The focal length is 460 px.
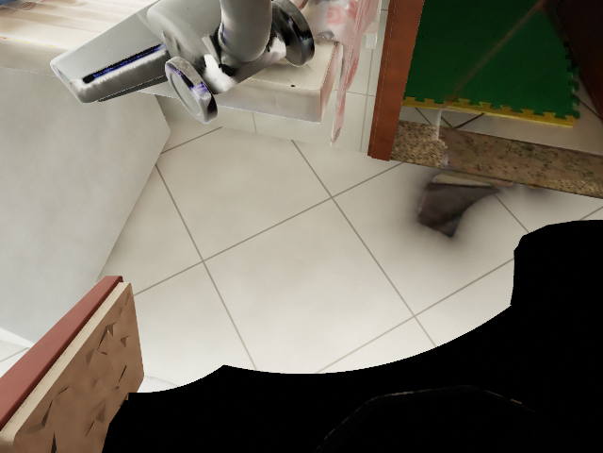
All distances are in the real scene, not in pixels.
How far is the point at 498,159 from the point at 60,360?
149.2cm

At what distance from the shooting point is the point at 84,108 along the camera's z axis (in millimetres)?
1041

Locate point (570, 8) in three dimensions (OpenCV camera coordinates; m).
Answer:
(0.938, -0.757, 1.610)

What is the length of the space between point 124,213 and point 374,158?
755 mm

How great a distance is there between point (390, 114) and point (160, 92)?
0.882 metres

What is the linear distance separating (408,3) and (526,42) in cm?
90.1

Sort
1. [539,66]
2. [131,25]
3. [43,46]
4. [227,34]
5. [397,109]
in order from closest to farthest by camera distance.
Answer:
[227,34] → [131,25] → [43,46] → [397,109] → [539,66]

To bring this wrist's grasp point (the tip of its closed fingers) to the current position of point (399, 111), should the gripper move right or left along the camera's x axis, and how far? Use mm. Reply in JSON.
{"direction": "right", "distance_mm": 254}

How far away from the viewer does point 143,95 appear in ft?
4.160

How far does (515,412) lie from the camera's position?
0.016m

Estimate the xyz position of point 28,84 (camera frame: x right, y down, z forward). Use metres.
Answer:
(-0.516, -0.268, 0.873)

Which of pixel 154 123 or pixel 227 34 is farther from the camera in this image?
pixel 154 123

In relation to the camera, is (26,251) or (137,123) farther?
(137,123)

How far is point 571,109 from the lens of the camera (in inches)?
58.22

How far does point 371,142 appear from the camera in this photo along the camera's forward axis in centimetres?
137.4

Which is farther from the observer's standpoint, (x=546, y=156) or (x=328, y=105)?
(x=546, y=156)

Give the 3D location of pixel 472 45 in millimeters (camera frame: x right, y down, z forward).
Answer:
(605, -638, 1633)

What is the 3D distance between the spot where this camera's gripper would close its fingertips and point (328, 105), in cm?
126.2

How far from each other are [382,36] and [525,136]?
2.175 ft

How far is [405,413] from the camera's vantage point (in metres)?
0.016

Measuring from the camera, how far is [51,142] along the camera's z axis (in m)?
0.963

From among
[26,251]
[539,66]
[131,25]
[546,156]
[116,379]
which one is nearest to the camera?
[116,379]

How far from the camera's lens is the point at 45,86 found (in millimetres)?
915

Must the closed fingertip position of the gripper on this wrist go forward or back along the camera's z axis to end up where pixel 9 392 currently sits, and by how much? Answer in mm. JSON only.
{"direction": "back", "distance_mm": 34}

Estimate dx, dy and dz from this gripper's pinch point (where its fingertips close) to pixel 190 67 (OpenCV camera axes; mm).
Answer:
(-90, -142, 261)

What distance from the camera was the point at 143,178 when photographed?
1.362 metres

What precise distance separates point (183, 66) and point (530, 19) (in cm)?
174.6
